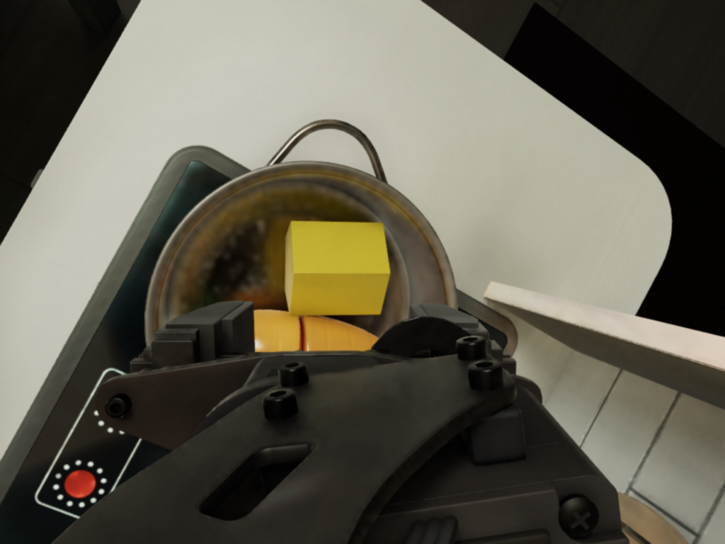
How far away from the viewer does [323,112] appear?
0.284m

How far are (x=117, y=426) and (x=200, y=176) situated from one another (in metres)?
0.153

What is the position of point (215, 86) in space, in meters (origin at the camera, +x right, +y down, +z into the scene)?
(-0.065, -0.083, 0.271)

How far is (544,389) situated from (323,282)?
0.152 metres

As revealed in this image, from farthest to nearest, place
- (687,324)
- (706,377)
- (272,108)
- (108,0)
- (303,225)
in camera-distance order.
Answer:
(687,324) > (108,0) > (272,108) > (303,225) > (706,377)

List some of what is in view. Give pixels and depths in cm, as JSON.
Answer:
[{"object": "yellow block", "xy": [317, 280], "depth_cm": 24.8}]

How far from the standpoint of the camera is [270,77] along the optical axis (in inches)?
10.89

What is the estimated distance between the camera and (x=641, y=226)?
0.335 m

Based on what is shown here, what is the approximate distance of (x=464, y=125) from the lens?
0.303m

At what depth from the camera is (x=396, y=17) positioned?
28.8cm

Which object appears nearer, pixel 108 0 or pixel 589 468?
pixel 589 468

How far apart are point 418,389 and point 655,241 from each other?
31.3 cm

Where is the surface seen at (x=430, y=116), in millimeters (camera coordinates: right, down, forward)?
(33, -76, 298)

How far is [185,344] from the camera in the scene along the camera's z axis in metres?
0.150

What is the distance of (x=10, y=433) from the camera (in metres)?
0.265

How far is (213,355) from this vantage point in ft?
0.511

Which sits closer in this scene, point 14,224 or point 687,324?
point 14,224

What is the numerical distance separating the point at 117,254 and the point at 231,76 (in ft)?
0.307
